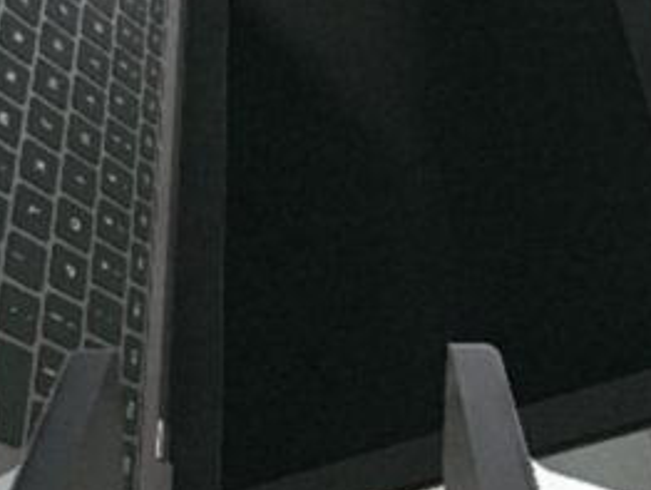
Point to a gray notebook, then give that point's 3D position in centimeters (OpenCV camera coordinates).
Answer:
(204,143), at (-5.0, -4.2, 45.2)

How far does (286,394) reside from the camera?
37.1 centimetres

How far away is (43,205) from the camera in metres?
0.372

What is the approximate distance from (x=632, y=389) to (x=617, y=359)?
10 millimetres

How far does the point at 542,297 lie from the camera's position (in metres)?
0.333

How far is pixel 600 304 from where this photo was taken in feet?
1.054

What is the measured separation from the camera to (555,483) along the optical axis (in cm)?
12.1

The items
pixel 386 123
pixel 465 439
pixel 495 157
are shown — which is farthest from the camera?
pixel 386 123

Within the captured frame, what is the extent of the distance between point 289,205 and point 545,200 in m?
0.104

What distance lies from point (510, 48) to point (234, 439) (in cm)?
16.5

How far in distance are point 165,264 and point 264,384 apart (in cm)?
6.9

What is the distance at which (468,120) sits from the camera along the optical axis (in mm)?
379

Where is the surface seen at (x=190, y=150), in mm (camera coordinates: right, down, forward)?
(-57, -40, 455)

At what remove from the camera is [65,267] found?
1.217 ft

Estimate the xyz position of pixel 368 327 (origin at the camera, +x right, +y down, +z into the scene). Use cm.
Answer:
(1.4, 2.6, 36.4)

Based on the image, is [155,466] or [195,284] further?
[195,284]

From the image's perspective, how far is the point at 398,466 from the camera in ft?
1.099

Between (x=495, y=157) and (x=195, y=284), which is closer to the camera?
(x=495, y=157)
